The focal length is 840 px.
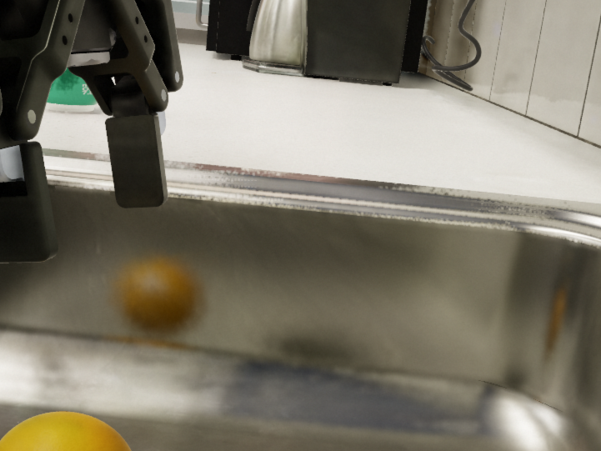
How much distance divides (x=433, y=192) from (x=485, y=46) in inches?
36.85

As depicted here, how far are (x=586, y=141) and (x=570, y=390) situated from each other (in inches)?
18.90

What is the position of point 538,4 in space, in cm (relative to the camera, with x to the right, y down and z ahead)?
(30.5, -28.2, 110.5)

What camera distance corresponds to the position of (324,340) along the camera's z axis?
1.583 feet

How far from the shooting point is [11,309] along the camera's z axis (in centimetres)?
47.5

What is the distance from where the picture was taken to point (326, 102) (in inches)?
40.23

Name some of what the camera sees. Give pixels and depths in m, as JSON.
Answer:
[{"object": "black coffee machine", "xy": [369, 22], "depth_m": 1.393}, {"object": "steel coffee carafe", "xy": [268, 45], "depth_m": 1.444}, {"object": "black power cord", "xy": [457, 80], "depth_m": 1.309}]

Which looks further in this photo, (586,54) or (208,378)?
(586,54)

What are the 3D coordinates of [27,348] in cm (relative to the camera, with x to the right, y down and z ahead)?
(-15.7, 7.1, 47.5)

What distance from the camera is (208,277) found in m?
0.474

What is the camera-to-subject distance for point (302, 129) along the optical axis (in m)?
0.750

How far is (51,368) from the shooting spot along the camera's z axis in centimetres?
47.2

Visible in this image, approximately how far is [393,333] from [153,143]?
203 mm

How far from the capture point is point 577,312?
46.1cm

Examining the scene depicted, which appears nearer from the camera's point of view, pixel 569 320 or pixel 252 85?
pixel 569 320

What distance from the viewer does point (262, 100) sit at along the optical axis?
972 mm

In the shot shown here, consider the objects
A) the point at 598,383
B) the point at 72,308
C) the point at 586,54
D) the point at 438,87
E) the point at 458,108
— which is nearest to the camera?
the point at 598,383

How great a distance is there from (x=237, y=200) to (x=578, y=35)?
61.9cm
